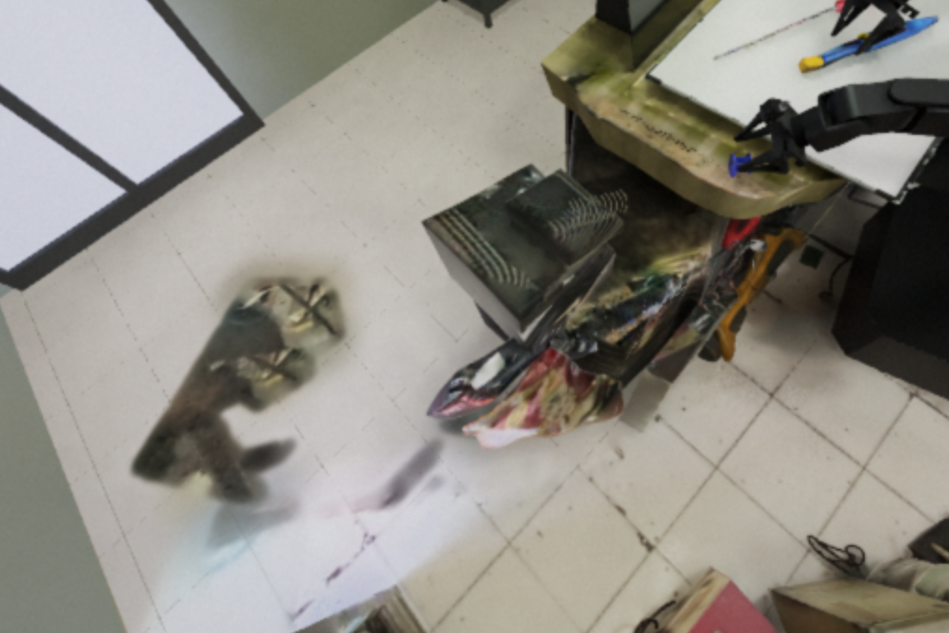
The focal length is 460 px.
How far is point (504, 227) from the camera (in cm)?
108.8
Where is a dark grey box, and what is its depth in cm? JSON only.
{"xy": [530, 221], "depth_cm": 100.3}
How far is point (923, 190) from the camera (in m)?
1.552
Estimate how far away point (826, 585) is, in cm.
124.7
